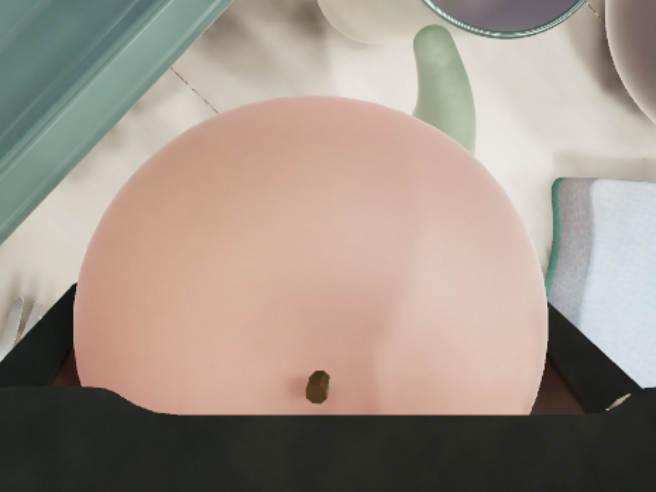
| measured depth of the surface at [445, 24] | 238 millimetres |
| the surface at [106, 45] depth estimate | 296 millimetres |
| the surface at [83, 2] camera depth | 295 millimetres |
| distance camera to the surface at [264, 55] | 322 millimetres |
| the surface at [247, 109] depth value | 118 millimetres |
